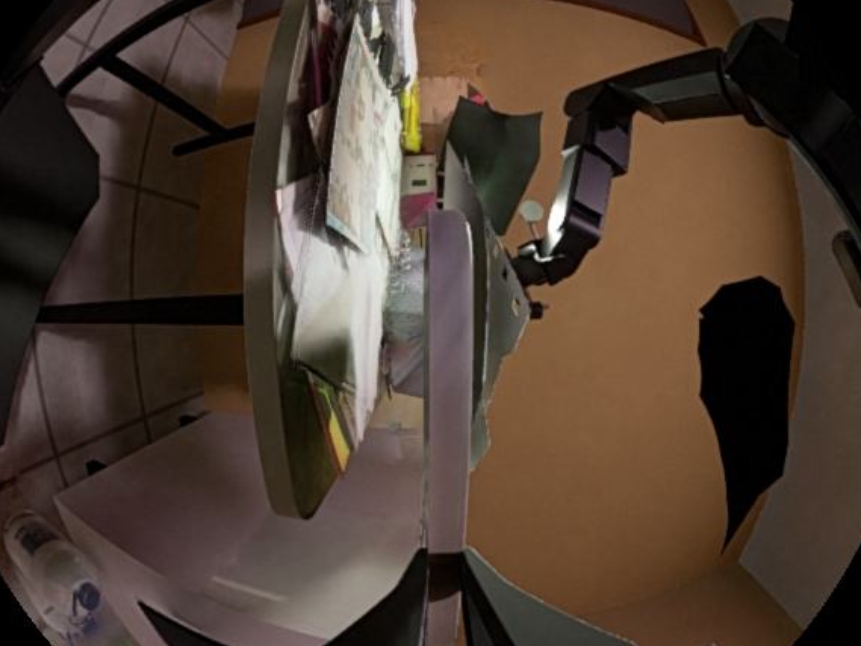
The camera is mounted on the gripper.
up or down in the picture so the gripper points at the colourful illustrated sheet at pixel x=353, y=173
Answer:
up
What lateral offset do the fingertips have to make up to be aligned with the colourful illustrated sheet at pixel x=353, y=173? Round it.
Answer:
left: 6 cm
Estimate the distance from the camera to the colourful illustrated sheet at pixel x=353, y=173. Round it.
Answer:
23 cm
